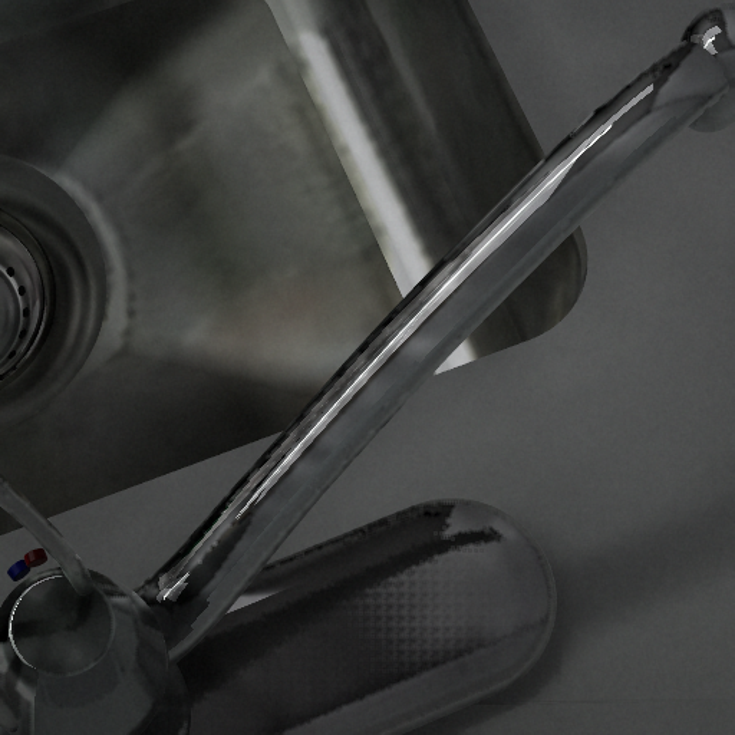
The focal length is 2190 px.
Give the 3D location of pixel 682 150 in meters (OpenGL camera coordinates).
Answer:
(0.100, 0.069, -0.696)

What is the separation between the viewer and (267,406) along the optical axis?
0.804 m

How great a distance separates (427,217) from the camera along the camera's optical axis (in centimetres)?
81.3

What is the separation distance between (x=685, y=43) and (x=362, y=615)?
0.602ft

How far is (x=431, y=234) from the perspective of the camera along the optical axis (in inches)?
31.96

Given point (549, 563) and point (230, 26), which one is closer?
point (549, 563)

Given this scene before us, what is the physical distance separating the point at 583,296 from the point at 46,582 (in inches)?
8.86

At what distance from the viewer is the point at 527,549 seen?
0.628m

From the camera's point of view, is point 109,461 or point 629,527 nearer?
point 629,527

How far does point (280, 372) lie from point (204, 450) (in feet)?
0.143

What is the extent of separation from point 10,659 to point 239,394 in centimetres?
30.6

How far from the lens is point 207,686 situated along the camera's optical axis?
605 mm

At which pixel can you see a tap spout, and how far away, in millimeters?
(379, 361), 550 millimeters

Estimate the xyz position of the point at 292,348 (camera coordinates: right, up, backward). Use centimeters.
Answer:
(-2.8, 0.7, -81.6)

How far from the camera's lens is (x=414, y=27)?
0.775m

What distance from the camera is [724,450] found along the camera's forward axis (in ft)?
2.159

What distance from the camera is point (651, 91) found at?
54.1 centimetres
